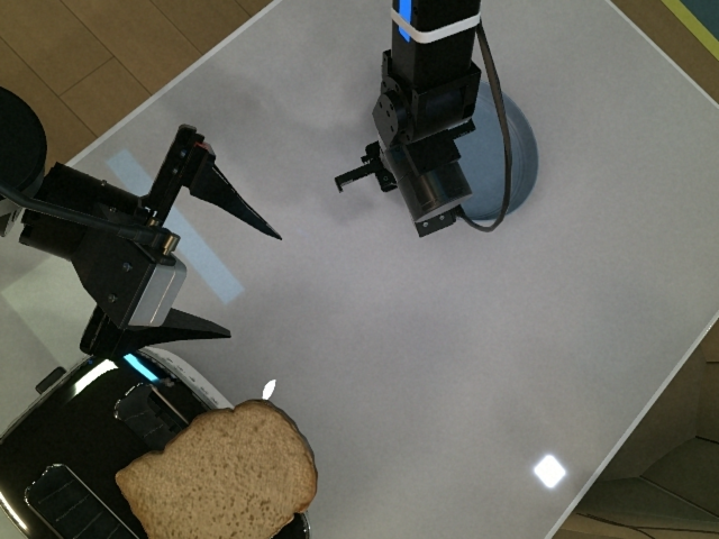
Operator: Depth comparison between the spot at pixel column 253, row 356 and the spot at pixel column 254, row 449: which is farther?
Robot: I think the spot at pixel column 253, row 356.
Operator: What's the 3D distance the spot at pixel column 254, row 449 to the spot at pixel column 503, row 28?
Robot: My estimate is 0.703 m.
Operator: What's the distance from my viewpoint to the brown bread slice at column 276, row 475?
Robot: About 0.498 m.
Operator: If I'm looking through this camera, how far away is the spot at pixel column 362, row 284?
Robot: Estimated at 0.751 m.
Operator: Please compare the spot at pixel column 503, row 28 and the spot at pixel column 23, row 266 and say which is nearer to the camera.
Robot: The nearer one is the spot at pixel column 23, row 266.
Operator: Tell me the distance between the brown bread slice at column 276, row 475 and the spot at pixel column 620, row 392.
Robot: Looks like 0.527 m.
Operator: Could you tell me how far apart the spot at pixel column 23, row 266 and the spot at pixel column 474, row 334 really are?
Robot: approx 0.573 m
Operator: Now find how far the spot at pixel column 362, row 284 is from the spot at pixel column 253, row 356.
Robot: Around 0.168 m, point to point.
